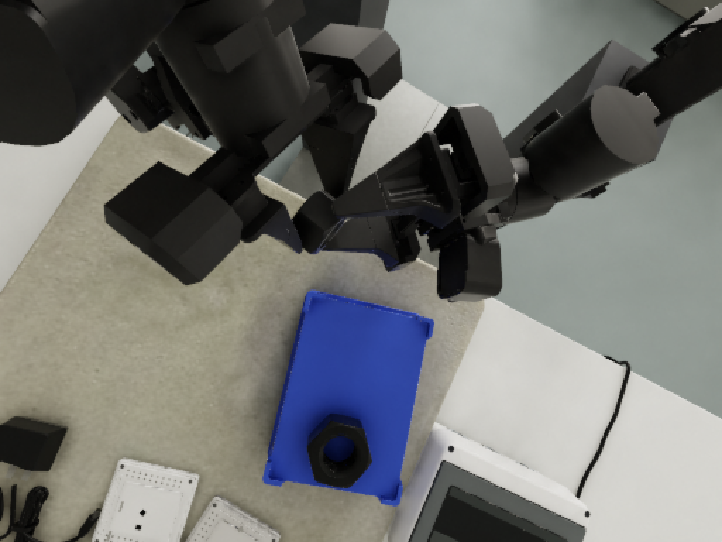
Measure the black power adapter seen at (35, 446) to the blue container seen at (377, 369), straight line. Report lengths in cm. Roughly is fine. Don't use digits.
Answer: thirty-four centimetres
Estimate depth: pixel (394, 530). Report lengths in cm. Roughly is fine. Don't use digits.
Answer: thirty-nine centimetres
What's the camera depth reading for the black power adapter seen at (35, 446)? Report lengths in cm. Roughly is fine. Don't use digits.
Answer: thirty-four centimetres
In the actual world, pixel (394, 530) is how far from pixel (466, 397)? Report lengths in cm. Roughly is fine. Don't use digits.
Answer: nineteen centimetres
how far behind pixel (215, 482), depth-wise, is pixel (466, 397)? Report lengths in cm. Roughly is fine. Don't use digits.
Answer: ten centimetres
